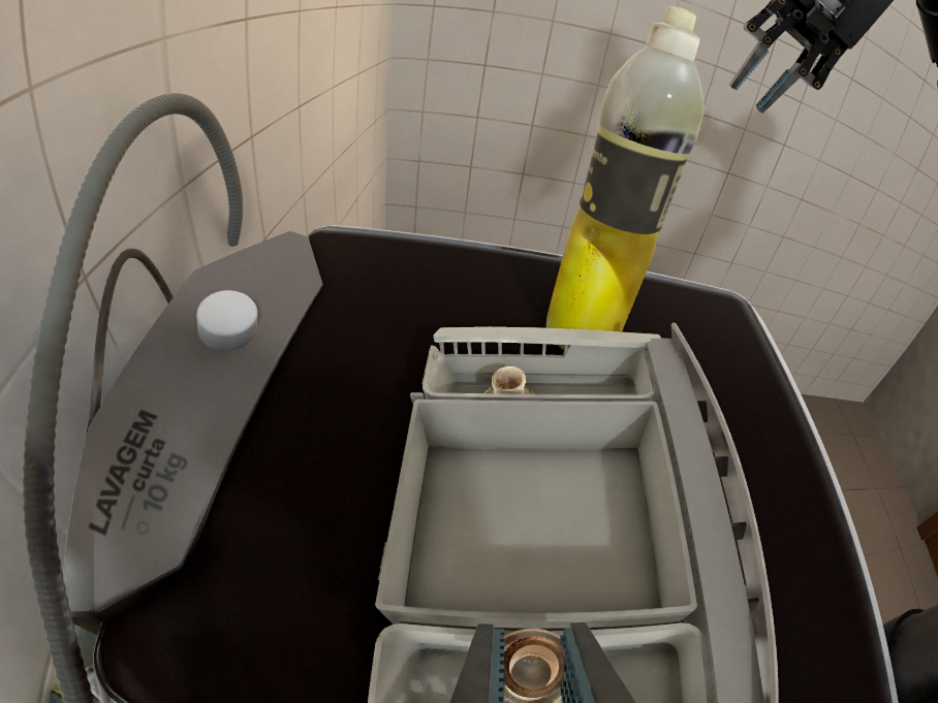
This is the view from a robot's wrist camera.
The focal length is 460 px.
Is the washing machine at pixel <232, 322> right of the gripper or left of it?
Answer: left
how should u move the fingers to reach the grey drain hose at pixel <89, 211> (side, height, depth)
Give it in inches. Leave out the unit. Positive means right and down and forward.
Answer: [-9.1, -6.8, 1.0]
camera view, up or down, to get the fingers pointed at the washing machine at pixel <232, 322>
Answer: up
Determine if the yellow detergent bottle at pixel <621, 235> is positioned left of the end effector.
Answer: No
